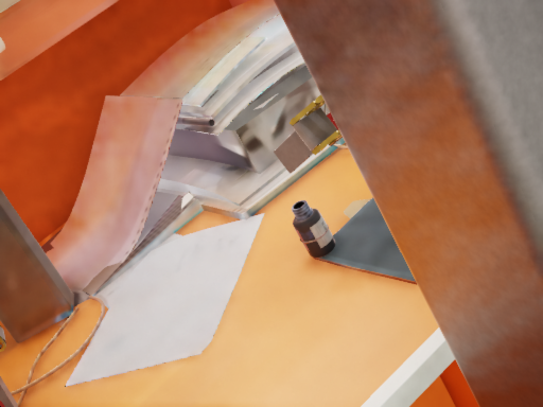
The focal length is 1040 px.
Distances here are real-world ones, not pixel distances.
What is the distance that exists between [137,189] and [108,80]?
0.764ft

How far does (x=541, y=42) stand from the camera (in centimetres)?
44.7

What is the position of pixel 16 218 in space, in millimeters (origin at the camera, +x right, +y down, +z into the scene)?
(-249, 15, 1014)

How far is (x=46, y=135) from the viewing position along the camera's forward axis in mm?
1256

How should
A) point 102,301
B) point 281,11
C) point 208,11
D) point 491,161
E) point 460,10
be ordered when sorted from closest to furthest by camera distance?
point 460,10 < point 491,161 < point 281,11 < point 102,301 < point 208,11

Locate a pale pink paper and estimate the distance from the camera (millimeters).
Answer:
(139,170), 1127 millimeters

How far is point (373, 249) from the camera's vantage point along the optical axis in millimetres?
867

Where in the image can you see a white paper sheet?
[168,288]

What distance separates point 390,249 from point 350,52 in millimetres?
392

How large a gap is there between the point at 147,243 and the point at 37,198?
0.245 meters

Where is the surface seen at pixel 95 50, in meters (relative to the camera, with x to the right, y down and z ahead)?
(-0.217, -0.189, 1.283)

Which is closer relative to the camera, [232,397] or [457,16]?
[457,16]

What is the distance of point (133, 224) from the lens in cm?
110.0

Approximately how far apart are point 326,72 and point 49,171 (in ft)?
2.656

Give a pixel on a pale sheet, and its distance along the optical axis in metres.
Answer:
(109, 297), 1.028 metres

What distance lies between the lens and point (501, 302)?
1.705 feet

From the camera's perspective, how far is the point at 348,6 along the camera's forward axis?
0.462 m

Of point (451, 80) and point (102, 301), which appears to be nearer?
point (451, 80)

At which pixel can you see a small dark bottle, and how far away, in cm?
[320, 245], 89.0 cm

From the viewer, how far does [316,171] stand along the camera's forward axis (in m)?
1.056

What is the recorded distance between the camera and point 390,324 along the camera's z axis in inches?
30.37
